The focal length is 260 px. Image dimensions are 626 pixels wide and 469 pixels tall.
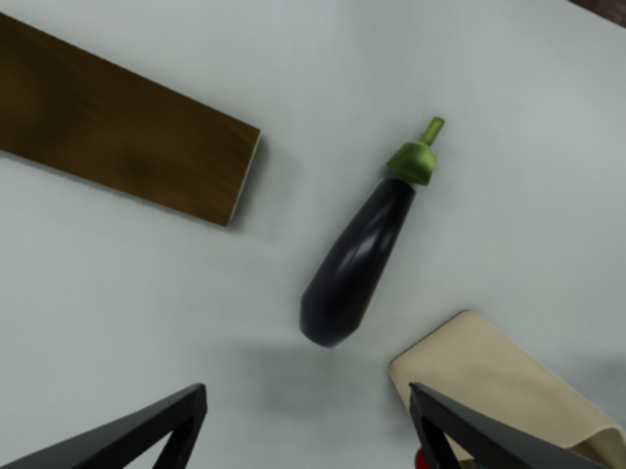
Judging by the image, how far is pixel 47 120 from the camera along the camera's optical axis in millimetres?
133

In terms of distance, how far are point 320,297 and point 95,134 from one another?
0.158 meters

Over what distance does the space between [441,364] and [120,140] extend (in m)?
0.274

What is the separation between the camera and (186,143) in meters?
0.145

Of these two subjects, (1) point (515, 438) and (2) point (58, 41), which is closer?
(1) point (515, 438)

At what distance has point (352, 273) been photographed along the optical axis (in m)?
0.165

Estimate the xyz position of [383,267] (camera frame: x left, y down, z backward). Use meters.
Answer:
(-0.048, 0.022, -0.172)

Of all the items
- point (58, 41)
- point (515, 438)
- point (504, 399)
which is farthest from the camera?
point (504, 399)

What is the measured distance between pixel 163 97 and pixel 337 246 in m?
0.132

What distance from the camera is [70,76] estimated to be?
129 millimetres

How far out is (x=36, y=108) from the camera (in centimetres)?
13.1

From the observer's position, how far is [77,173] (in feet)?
0.466

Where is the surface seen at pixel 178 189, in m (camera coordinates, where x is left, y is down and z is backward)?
(0.080, -0.027, -0.152)

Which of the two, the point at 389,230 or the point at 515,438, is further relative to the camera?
the point at 389,230

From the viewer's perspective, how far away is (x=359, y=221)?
17.1 centimetres

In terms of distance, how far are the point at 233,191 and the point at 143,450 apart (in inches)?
4.78

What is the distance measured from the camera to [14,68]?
0.125m
